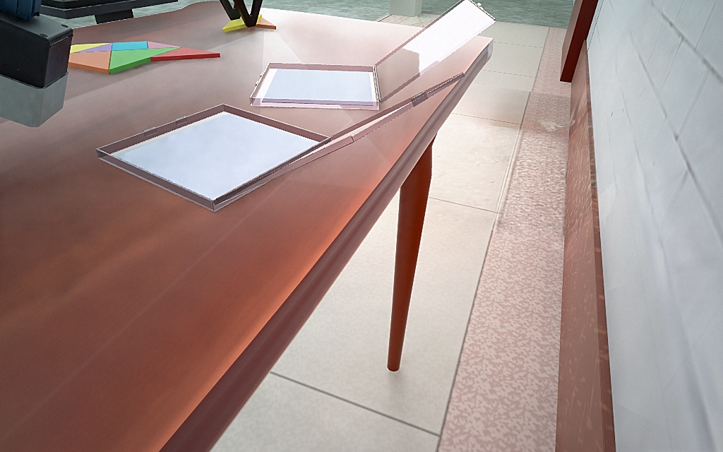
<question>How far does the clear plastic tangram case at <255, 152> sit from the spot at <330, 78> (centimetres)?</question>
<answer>18 centimetres.</answer>
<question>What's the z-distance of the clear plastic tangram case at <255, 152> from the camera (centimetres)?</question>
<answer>33 centimetres.</answer>
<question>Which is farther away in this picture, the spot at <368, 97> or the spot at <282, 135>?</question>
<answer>The spot at <368, 97>.</answer>
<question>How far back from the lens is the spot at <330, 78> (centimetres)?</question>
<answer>48 centimetres.</answer>
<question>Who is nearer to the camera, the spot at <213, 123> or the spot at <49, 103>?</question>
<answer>The spot at <49, 103>.</answer>
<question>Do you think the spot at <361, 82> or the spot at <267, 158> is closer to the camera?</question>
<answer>The spot at <267, 158>.</answer>
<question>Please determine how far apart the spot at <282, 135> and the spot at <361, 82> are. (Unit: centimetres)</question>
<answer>15 centimetres.</answer>
